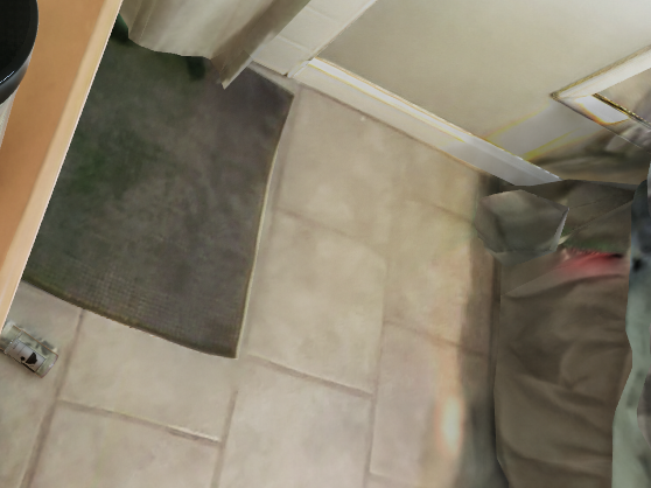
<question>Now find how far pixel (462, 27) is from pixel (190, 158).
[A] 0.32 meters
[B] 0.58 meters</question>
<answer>B</answer>
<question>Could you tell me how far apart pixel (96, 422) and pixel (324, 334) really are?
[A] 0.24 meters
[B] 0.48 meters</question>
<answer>B</answer>
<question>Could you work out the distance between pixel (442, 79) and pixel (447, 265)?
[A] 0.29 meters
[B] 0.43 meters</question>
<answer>B</answer>
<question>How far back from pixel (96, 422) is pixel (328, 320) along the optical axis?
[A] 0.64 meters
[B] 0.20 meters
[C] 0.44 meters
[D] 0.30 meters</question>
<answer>D</answer>
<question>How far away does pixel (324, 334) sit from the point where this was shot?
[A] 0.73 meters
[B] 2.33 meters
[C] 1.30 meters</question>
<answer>C</answer>
